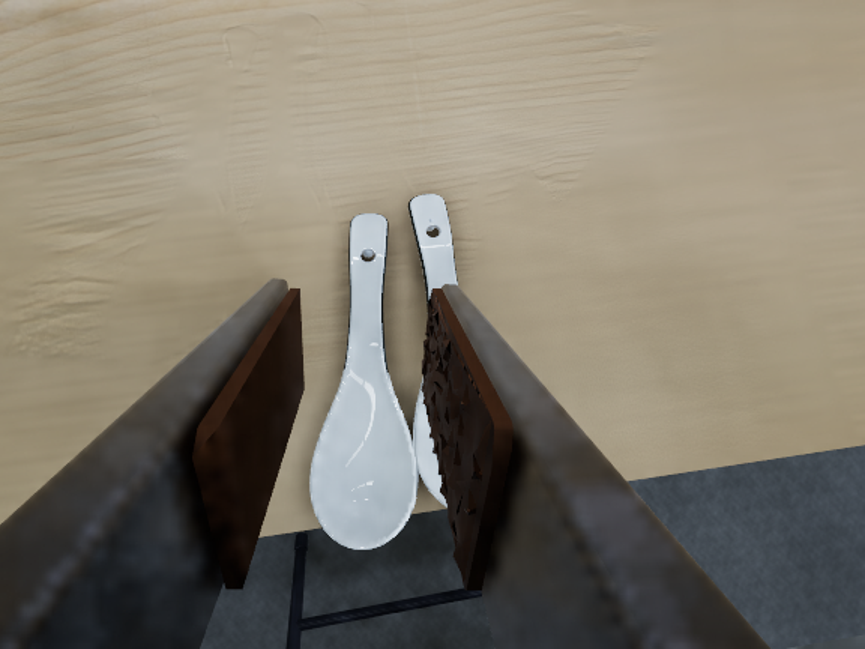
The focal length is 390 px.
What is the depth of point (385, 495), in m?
0.166
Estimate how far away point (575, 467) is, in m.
0.033
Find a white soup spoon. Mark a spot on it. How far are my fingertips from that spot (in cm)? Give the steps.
Where the fingertips would meet: at (363, 340), depth ≈ 8.8 cm
White soup spoon: at (374, 505), depth ≈ 16.5 cm
Forward = object depth − fingertip depth = 16.5 − 8.8 = 7.7 cm
Right of the fingertips ≈ 0.0 cm
Down from the fingertips ≈ 7.2 cm
Distance = √(forward² + right² + down²) = √(7.7² + 0.0² + 7.2²) = 10.5 cm
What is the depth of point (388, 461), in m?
0.168
